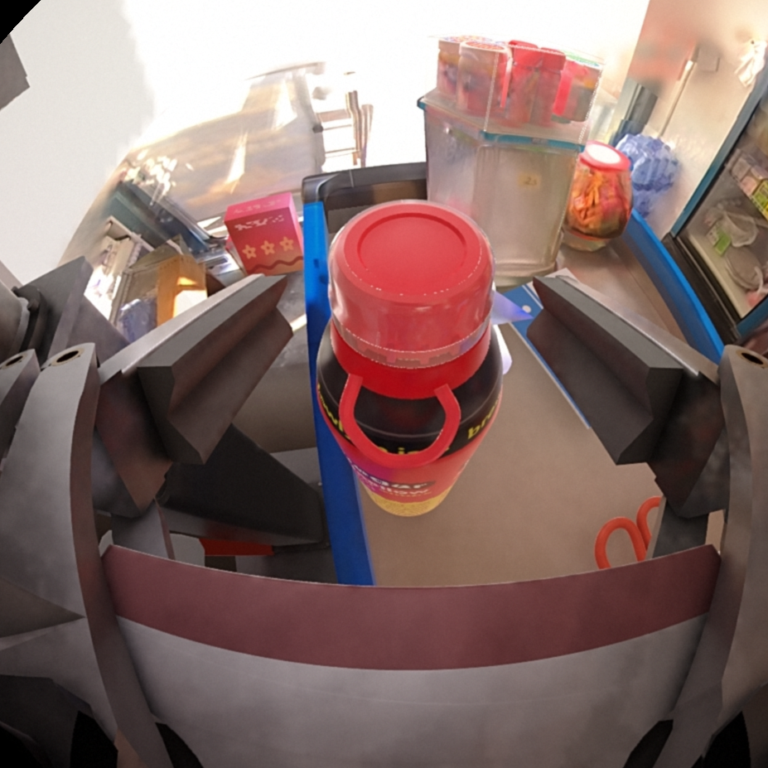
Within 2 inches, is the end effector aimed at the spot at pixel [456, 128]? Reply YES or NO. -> NO
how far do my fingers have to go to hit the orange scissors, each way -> Right: 9.4 inches, down: 10.0 inches, forward: 3.0 inches
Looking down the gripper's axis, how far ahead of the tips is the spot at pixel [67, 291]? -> 3.3 inches
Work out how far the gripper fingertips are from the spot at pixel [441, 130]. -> 13.8 inches
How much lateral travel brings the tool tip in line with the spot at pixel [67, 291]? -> Left: 10.2 inches
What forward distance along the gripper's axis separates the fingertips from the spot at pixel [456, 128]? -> 12.1 inches
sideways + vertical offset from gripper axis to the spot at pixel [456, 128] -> Right: 2.0 inches, up: 4.5 inches
